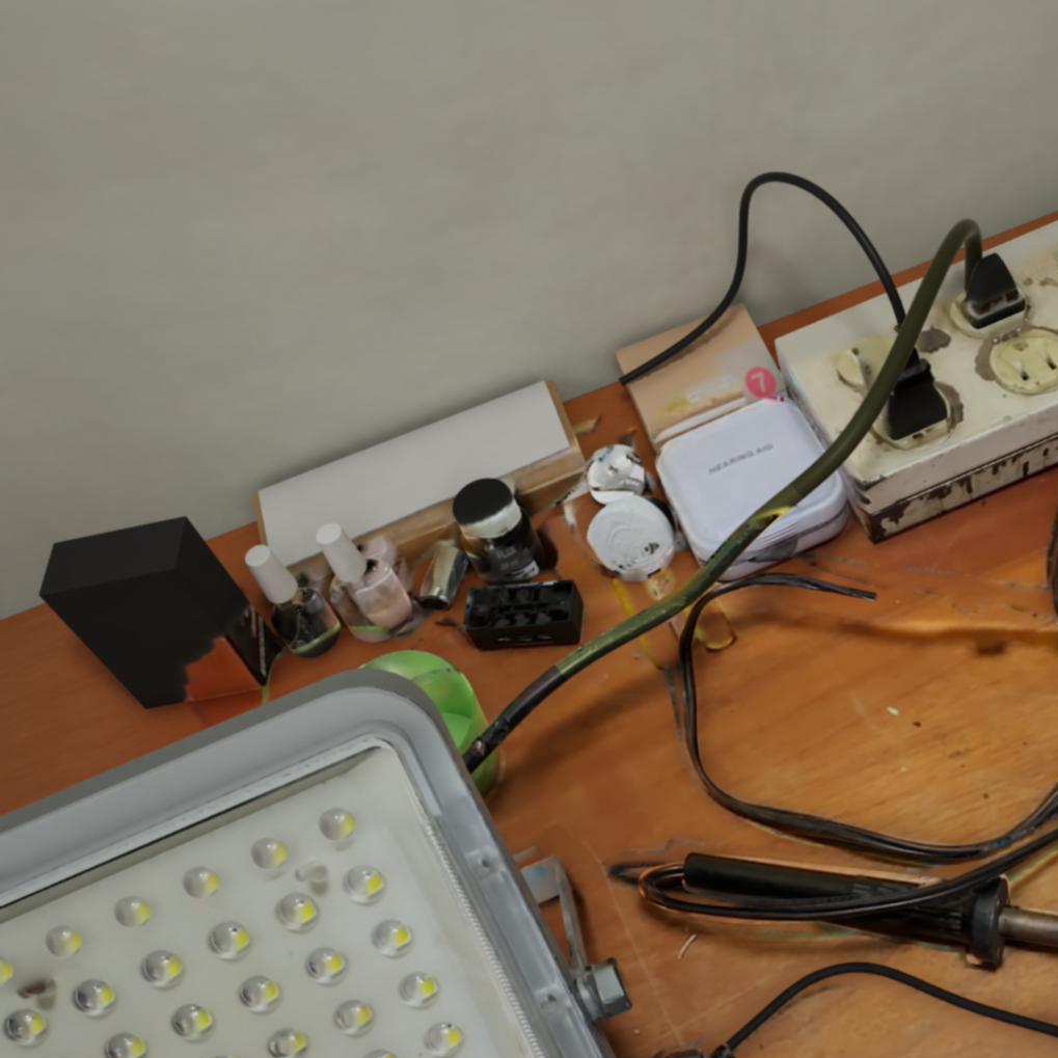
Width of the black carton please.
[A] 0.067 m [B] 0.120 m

[A]

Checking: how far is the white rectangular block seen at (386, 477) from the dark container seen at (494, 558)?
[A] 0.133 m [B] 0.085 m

[B]

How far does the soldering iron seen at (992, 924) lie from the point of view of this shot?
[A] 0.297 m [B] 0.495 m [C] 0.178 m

[B]

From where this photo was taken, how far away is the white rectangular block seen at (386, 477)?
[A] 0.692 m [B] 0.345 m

[A]

